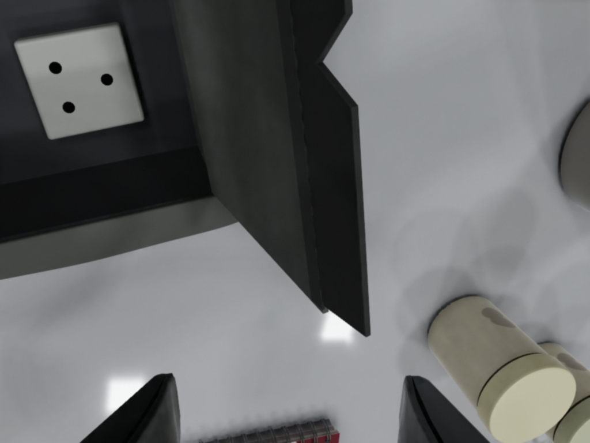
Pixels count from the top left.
Work out how far the surface at (468, 414) is from the surface at (285, 38).
[a] 13.2 inches
[b] 2.8 inches
[c] 6.1 inches
[a] 13.2 inches
What's the camera depth reading for the surface at (468, 414)?
[a] 15.0 inches
[b] 4.2 inches
[c] 28.2 inches
[d] 8.0 inches
[a] 15.0 inches
Say which is nearer to the lens: the surface at (284, 177) or the surface at (117, 88).
[a] the surface at (117, 88)
[b] the surface at (284, 177)
[b] the surface at (284, 177)
Tell me how far into the scene the surface at (285, 38) sits, measured from the camera.
[a] 5.0 inches
[b] 10.0 inches
[c] 20.0 inches
[a] 5.0 inches
Which is closer: the surface at (195, 26), the surface at (239, 319)?
[a] the surface at (195, 26)
[b] the surface at (239, 319)
[a] the surface at (195, 26)
depth from camera for the surface at (307, 87)
[a] 2.3 inches
[b] 3.4 inches
[c] 1.6 inches
[d] 5.0 inches
[d] 5.0 inches
Give an estimate of the distance between the surface at (239, 319) and the surface at (307, 87).
[a] 2.8 inches
[b] 7.3 inches
[c] 4.5 inches
[d] 11.8 inches
[b] 7.3 inches
